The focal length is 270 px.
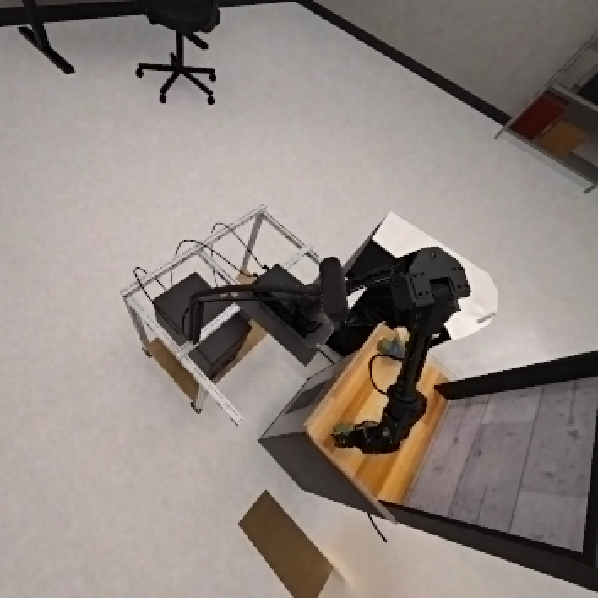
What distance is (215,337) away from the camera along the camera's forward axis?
0.720 meters

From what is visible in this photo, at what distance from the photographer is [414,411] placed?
1.544 ft

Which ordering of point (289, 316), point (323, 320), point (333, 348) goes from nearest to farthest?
1. point (323, 320)
2. point (289, 316)
3. point (333, 348)

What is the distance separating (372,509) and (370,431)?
0.257m

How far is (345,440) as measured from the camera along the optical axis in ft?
1.894

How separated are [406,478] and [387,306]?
1.579 feet

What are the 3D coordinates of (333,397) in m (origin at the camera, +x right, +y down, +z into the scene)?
(0.071, 0.239, 0.697)

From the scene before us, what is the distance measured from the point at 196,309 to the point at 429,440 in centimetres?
64.7

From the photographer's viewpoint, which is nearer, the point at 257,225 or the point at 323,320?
the point at 323,320

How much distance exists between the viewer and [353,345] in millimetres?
1280

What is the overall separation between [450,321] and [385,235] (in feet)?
1.247

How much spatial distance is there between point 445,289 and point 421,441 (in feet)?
1.626

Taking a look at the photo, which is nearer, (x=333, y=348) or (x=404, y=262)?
(x=404, y=262)

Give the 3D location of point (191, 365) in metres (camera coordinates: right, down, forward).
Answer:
(-0.259, 0.156, 0.610)

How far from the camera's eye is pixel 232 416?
590 mm

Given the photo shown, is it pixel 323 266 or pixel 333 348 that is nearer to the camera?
pixel 323 266

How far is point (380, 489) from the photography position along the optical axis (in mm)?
640

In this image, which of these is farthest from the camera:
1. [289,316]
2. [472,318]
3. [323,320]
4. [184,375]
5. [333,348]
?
[333,348]

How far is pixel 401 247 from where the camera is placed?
3.732 ft

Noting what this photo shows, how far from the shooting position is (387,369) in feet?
2.605

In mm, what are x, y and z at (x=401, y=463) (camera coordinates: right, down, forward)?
(217, 373, 685)

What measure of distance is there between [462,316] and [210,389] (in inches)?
34.94

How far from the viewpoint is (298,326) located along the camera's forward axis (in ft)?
2.235
